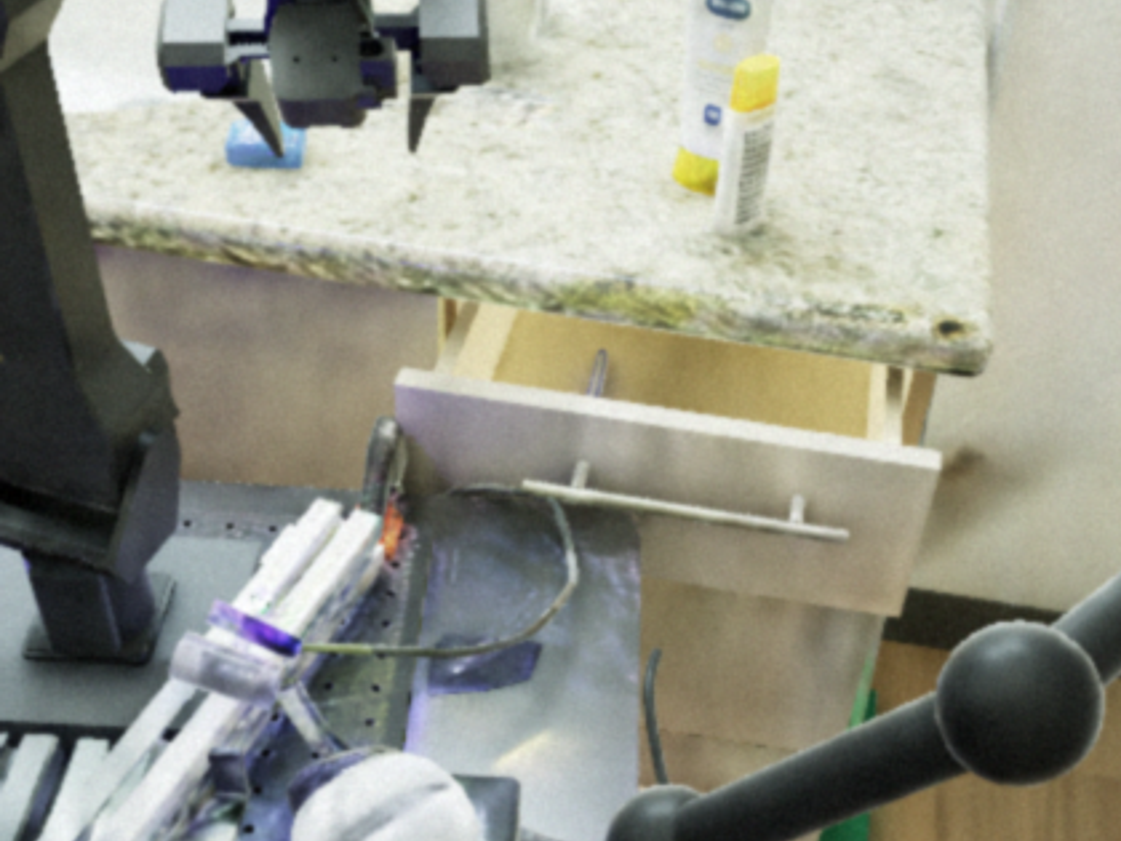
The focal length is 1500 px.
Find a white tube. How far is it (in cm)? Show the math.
Pixel: (745, 193)
Edge pixels: (736, 234), (751, 112)
Size in the image = sqrt((751 - 736)**2 + (234 - 112)**2) = 123 px
True size ~ 8.5 cm
Distance = focal length * true size / size in the image = 1500 * 8.5 / 123 = 103.7 cm
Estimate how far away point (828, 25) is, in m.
1.26
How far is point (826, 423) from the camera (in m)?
1.14
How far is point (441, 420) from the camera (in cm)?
95.4
